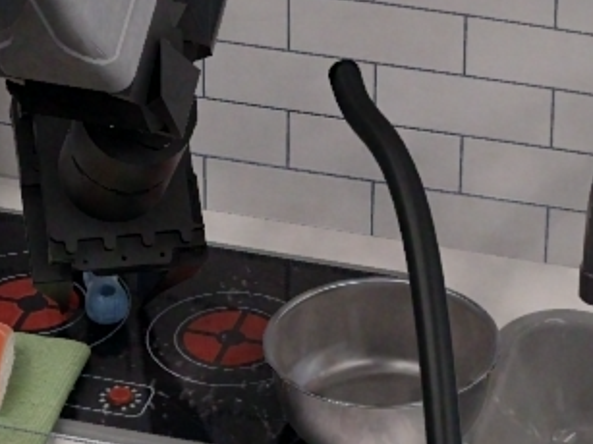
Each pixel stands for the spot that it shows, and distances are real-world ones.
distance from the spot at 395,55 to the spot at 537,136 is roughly 0.1 meters
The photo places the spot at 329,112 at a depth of 1.7 meters.
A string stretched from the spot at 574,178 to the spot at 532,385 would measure 0.1 meters.
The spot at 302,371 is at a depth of 1.6 meters.
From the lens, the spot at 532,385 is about 1.6 meters away.
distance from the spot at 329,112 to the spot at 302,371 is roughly 0.2 meters
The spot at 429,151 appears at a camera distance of 1.7 meters.
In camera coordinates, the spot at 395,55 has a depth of 1.7 meters.
